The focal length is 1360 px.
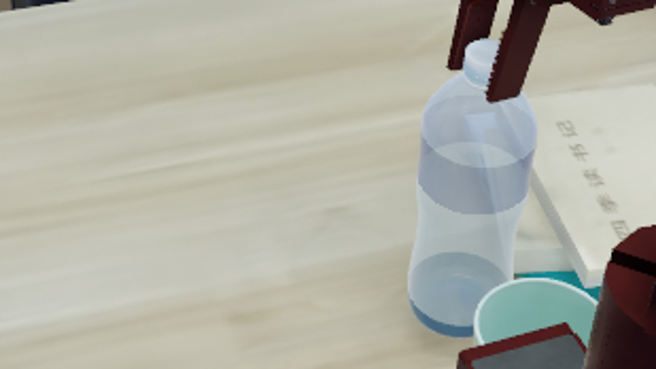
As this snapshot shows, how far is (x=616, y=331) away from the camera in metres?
0.35

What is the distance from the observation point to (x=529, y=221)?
926 millimetres

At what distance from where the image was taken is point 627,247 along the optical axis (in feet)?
1.20

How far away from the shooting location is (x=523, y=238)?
913 mm

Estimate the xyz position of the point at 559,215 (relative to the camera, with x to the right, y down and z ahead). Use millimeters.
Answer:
(155, 21, 907)

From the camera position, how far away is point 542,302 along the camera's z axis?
79.8 centimetres

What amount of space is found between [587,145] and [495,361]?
20.37 inches

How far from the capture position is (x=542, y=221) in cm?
92.7

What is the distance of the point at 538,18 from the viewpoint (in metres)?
0.72

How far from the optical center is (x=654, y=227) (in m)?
0.37

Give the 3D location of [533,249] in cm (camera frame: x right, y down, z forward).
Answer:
(13.8, 4.3, 90.6)

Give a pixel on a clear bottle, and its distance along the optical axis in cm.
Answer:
(491,177), 77.1 cm
